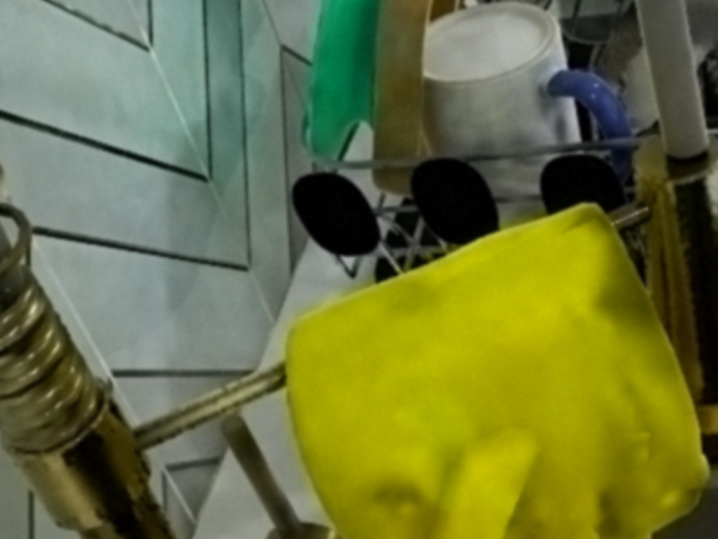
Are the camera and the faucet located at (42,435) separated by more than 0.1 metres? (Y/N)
Y

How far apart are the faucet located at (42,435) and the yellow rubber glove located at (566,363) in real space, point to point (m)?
0.153

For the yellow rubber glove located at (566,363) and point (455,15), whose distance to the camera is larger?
point (455,15)

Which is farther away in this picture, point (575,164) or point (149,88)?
point (149,88)

